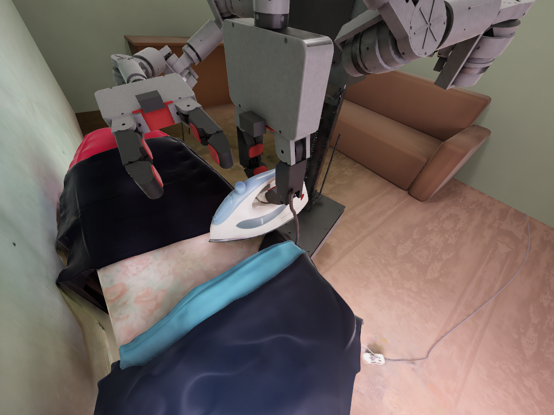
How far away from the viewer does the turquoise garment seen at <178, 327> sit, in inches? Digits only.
12.3
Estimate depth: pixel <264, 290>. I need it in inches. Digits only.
14.3
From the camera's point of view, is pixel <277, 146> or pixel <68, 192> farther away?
pixel <68, 192>
